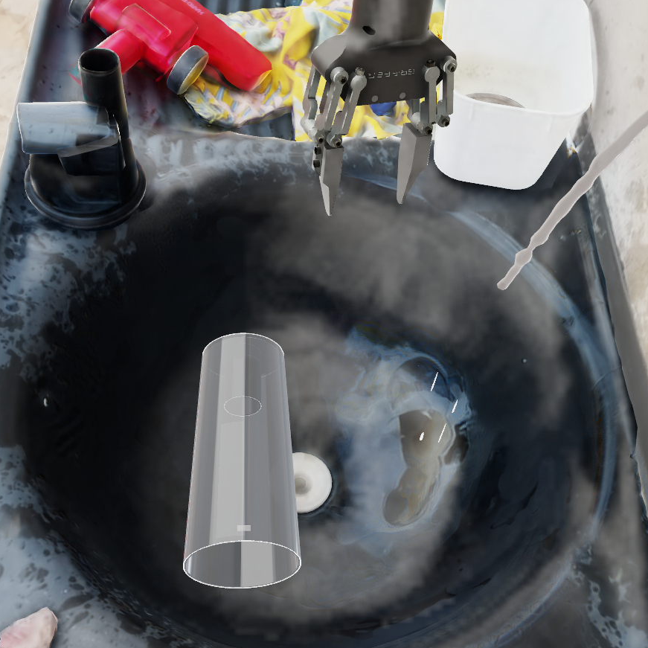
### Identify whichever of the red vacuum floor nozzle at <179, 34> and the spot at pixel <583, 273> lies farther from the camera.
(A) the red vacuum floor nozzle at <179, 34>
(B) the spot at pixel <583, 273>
A

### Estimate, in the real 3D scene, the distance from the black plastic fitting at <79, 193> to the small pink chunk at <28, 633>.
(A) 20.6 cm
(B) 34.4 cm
B

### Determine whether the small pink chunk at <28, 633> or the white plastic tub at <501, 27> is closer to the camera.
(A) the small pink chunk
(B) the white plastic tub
A

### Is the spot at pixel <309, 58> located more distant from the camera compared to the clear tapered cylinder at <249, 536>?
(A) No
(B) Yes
B

